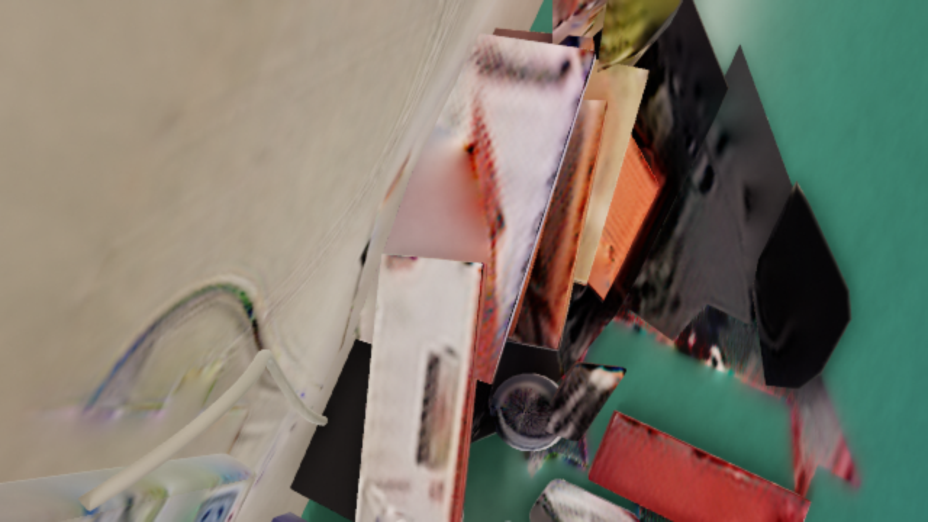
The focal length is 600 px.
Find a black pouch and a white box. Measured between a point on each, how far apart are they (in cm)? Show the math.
Black pouch: pixel (818, 312), depth ≈ 47.4 cm
White box: pixel (398, 463), depth ≈ 41.8 cm
Gap across the image ≈ 33.9 cm
Depth gap = 47.4 - 41.8 = 5.6 cm
Total distance = √(gap across the image² + depth gap²) = √(33.9² + 5.6²) = 34.4 cm
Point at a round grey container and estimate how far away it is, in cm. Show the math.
Position in the image: (532, 418)
Edge pixels: (522, 374), (526, 450)
Apparent size = √((526 - 522)² + (450 - 374)²) = 76 px
Physical size ≈ 5.6 cm
Depth = focal length × physical size / apparent size = 600 × 5.6 / 76 = 44.2 cm
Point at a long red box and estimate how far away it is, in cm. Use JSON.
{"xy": [641, 460], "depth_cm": 45.8}
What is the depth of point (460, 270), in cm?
41.1
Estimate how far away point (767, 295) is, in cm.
47.9
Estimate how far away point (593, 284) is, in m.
0.496
